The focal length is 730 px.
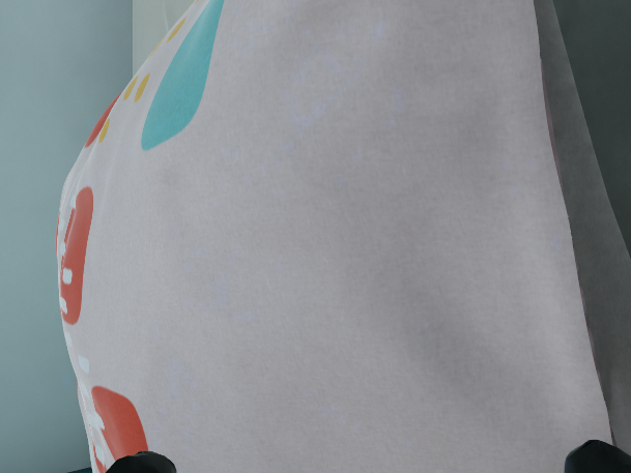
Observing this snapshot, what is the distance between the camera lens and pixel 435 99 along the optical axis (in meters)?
0.182

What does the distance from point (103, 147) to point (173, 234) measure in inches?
4.00

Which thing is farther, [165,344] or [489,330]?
[165,344]

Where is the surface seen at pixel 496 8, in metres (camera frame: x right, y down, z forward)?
(0.042, -0.053, 0.171)

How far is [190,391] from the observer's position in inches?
10.08

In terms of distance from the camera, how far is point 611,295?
19.1 centimetres

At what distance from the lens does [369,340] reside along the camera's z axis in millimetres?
208

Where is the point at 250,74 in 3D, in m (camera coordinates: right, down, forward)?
(-0.018, -0.045, 0.202)

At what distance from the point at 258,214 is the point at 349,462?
0.088 metres

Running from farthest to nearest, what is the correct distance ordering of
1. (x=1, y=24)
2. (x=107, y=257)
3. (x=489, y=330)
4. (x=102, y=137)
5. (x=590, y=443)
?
1. (x=1, y=24)
2. (x=102, y=137)
3. (x=107, y=257)
4. (x=489, y=330)
5. (x=590, y=443)

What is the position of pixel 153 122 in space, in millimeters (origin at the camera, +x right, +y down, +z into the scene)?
(-53, -37, 243)

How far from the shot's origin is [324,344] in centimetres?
21.5

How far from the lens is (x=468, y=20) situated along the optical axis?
174mm

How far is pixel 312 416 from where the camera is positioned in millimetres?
233

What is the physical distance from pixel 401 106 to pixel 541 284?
0.058 metres

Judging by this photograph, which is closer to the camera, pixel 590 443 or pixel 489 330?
pixel 590 443

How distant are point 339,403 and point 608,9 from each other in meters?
0.166

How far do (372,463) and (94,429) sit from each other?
0.547 ft

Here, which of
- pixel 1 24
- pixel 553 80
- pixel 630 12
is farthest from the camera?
pixel 1 24

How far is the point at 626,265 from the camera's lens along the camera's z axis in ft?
0.657

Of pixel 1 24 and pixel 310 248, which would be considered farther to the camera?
pixel 1 24

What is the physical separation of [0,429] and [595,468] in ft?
4.548

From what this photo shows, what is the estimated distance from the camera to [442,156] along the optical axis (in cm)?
18.6
